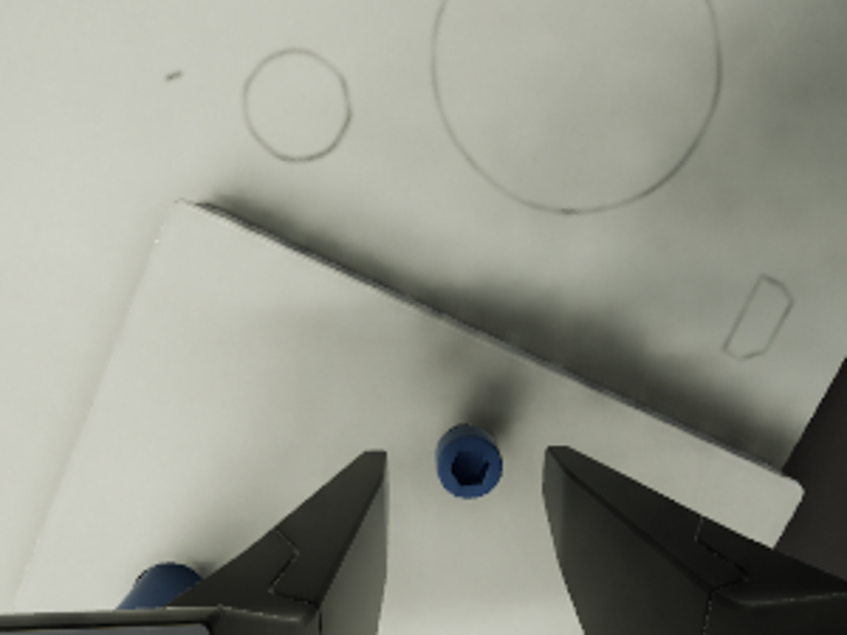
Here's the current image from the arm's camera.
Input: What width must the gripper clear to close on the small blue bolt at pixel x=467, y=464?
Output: 14 mm.
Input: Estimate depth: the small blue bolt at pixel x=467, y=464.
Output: 120 mm.
